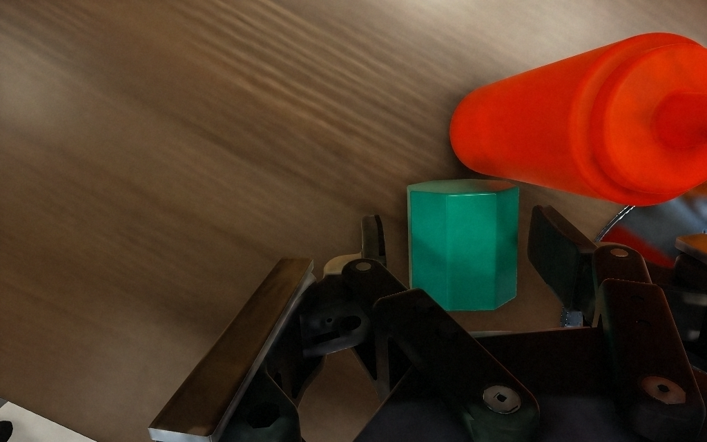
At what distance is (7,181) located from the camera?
0.595ft

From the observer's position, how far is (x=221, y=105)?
6.87 inches

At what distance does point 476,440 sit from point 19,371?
21.1 cm

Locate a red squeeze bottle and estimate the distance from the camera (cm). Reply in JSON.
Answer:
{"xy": [639, 138], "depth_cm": 8.4}

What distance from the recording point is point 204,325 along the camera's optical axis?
0.633 ft

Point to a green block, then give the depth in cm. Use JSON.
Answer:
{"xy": [476, 231], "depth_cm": 14.5}

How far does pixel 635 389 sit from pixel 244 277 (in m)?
0.148

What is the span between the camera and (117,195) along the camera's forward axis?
0.182 meters

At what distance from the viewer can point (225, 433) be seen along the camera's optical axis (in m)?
0.073

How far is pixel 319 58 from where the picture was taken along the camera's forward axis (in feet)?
0.561

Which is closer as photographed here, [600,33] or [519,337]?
[519,337]

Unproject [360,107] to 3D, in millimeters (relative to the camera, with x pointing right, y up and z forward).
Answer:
(3, 44, 174)

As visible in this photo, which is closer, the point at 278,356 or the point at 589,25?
the point at 278,356

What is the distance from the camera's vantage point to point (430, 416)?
0.251ft

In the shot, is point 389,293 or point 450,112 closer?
point 389,293

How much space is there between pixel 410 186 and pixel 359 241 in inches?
1.37

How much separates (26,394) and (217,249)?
11.1cm

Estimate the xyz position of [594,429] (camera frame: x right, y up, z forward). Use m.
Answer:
(0.039, -0.033, 0.072)

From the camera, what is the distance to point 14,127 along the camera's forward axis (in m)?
0.177
